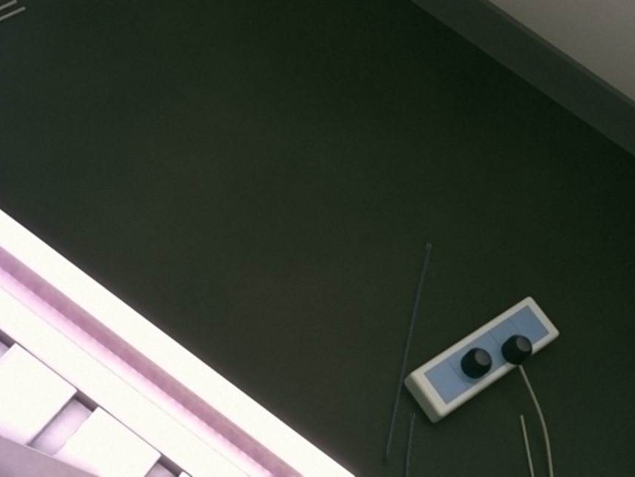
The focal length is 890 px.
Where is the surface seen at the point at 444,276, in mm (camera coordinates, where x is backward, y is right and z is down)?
(-1387, 200, 60)

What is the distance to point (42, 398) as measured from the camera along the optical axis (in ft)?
1.08

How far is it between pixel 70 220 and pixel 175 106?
0.27 meters

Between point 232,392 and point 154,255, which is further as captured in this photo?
point 154,255

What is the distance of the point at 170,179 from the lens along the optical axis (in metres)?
1.34

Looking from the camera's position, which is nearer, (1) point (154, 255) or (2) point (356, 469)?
(2) point (356, 469)

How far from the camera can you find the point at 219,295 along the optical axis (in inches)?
50.02

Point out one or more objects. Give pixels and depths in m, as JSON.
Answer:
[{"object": "white blue box", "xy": [522, 337], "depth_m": 1.279}]

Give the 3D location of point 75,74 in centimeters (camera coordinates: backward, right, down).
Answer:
(-139.2, -37.9, -25.7)

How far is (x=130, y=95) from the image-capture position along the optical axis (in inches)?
55.08

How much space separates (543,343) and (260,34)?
27.66 inches

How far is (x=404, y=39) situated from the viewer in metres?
1.62

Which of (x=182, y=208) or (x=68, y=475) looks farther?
(x=182, y=208)

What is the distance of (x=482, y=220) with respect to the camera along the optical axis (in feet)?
4.79

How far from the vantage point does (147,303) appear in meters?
1.24

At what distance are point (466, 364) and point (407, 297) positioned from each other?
15.1 centimetres

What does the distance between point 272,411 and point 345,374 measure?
0.12 metres

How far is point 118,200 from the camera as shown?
1.30 meters
